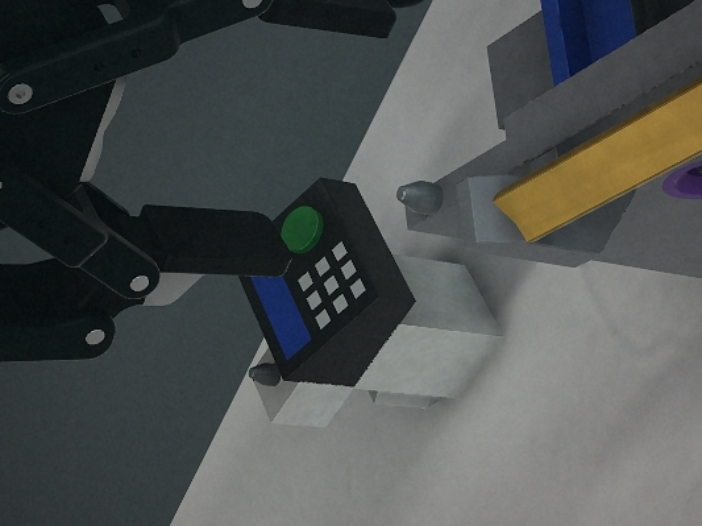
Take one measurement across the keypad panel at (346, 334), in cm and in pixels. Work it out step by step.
Actual size ≈ 6.7 cm
Edge pixels: (280, 424), (405, 255)
Size in pixels = √((405 − 280)² + (424 − 255)²) = 210 px
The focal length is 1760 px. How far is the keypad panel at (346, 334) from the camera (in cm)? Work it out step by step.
Distance from the camera = focal length × actual size / size in pixels = 1760 × 6.7 / 210 = 56.2 cm
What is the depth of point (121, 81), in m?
0.407
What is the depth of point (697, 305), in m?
0.498
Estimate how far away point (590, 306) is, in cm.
53.2
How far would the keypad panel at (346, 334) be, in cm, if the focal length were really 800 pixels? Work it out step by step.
Distance from the camera = focal length × actual size / size in pixels = 800 × 6.7 / 210 = 25.5 cm
